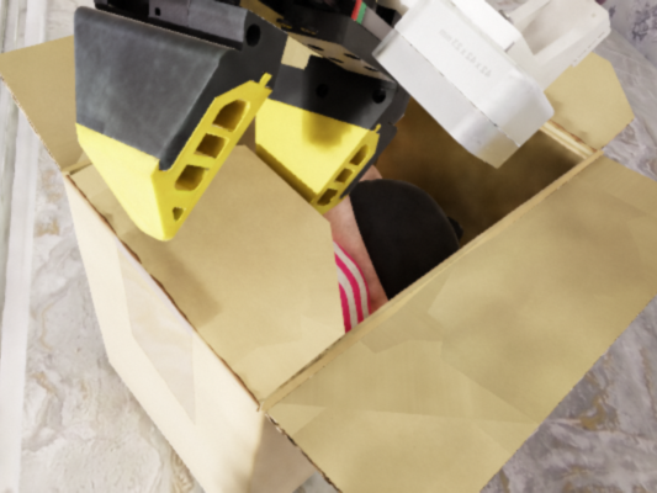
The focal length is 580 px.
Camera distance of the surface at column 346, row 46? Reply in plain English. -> The distance between the lens and the surface at column 346, row 46 is 183 millimeters.
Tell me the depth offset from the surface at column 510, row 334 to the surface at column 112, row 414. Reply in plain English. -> Behind the surface at column 510, row 334, at a greater camera distance, sits the surface at column 112, row 414, by 125 millimeters.
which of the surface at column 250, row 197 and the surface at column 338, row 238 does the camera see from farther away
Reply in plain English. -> Of the pair the surface at column 250, row 197 and the surface at column 338, row 238, the one farther out is the surface at column 338, row 238.
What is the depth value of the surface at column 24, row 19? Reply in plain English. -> The photo places the surface at column 24, row 19 at a depth of 623 millimeters.
